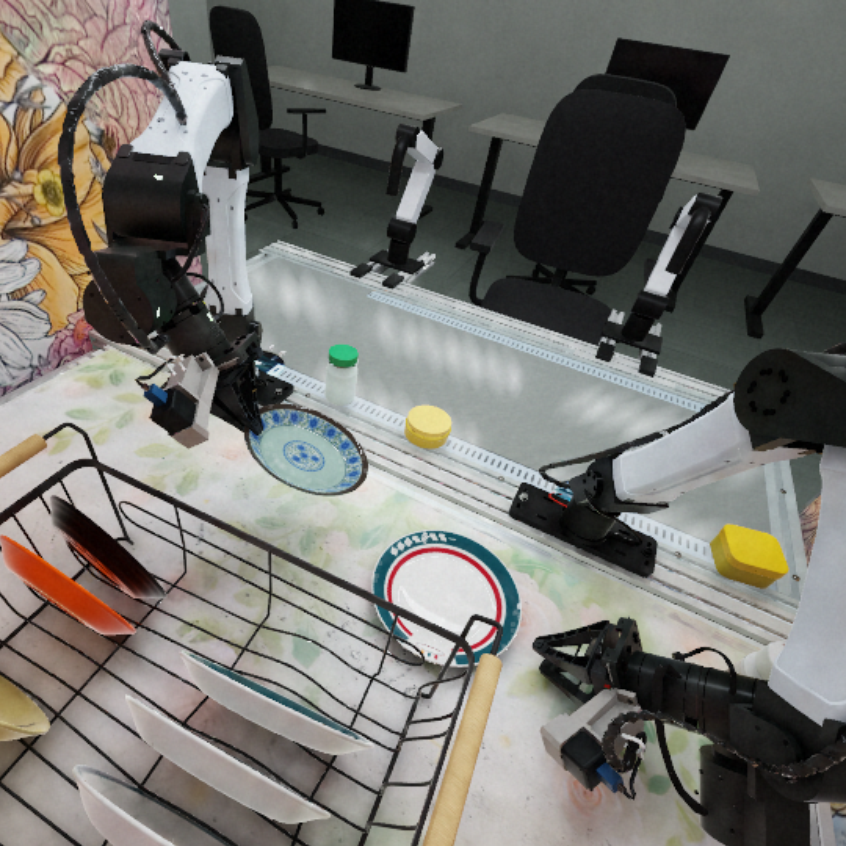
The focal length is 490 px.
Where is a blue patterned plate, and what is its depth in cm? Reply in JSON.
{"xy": [315, 448], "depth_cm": 60.1}
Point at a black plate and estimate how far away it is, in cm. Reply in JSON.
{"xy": [75, 531], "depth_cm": 45.0}
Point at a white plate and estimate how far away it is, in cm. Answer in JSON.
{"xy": [201, 760], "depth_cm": 31.3}
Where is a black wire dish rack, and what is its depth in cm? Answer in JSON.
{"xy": [444, 840], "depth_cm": 27.6}
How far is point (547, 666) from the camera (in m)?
0.54
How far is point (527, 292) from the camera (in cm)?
193.2
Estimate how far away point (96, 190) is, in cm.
83.9
